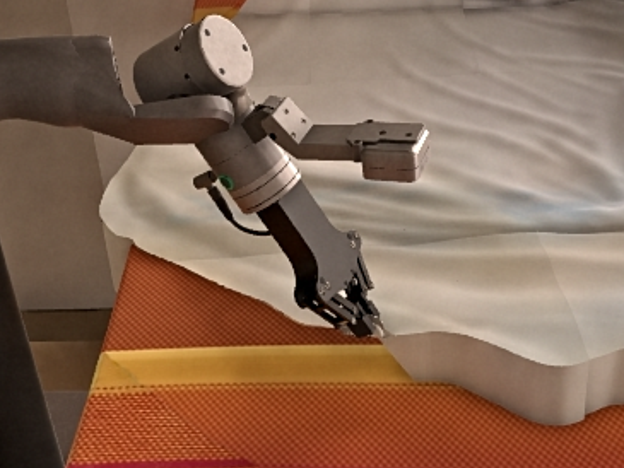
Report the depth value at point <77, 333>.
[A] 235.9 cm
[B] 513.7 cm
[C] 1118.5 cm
A
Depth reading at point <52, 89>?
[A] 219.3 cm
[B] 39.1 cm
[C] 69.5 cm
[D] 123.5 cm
C
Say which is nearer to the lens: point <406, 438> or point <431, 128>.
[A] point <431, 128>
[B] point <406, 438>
B
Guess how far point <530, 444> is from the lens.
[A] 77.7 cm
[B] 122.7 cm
A
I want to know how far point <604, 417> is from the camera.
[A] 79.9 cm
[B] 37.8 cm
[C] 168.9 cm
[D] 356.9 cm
A
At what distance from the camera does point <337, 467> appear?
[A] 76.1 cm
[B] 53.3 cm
A
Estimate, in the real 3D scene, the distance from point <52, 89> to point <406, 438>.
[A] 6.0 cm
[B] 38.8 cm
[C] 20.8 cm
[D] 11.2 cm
B
